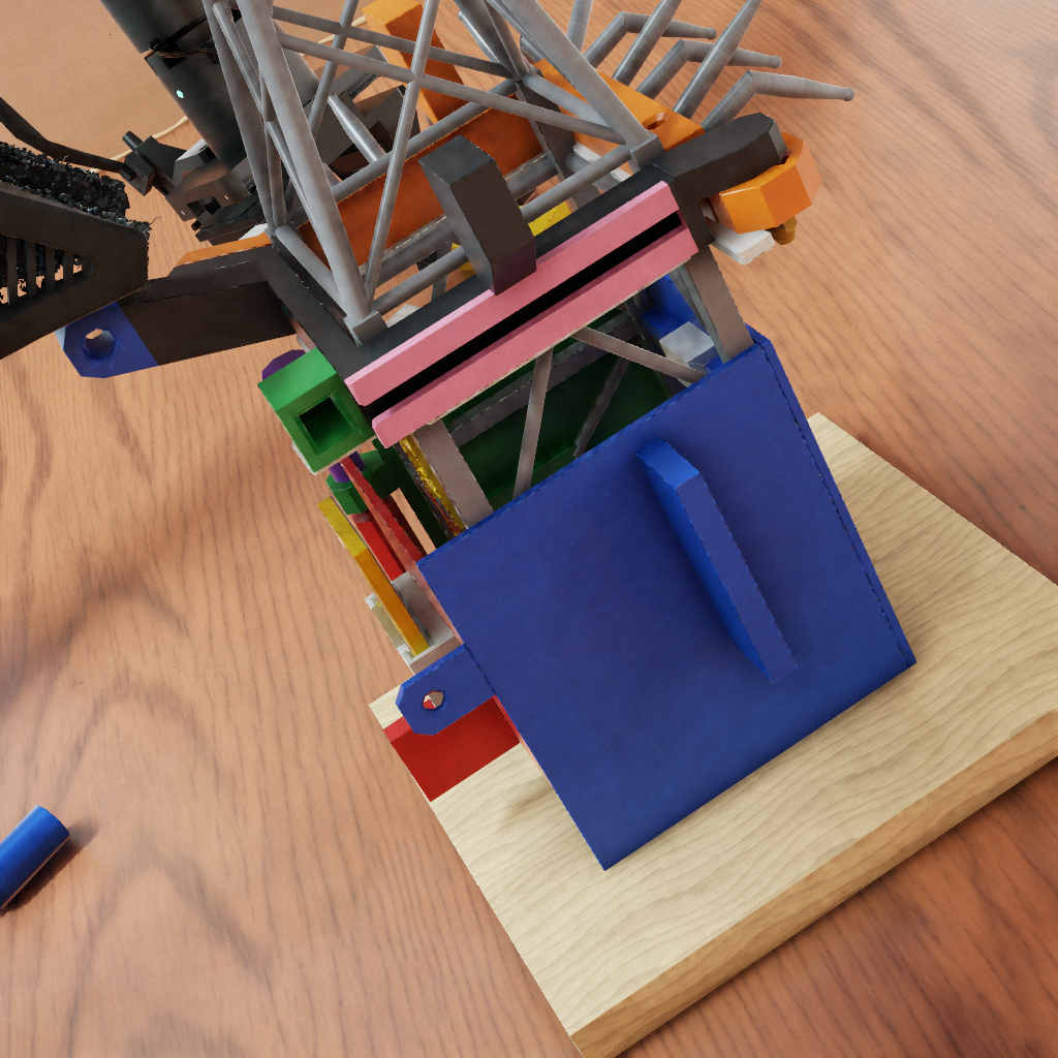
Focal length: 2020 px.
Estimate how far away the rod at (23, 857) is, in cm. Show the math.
Real size ≈ 1.7 cm
Endpoints: (3, 839), (37, 871)
Size in the image = √((37 − 3)² + (871 − 839)²) = 47 px
Distance = focal length × real size / size in the image = 2020 × 1.7 / 47 = 73.1 cm
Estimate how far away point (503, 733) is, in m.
0.607
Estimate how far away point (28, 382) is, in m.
1.118
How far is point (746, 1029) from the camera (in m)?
0.536
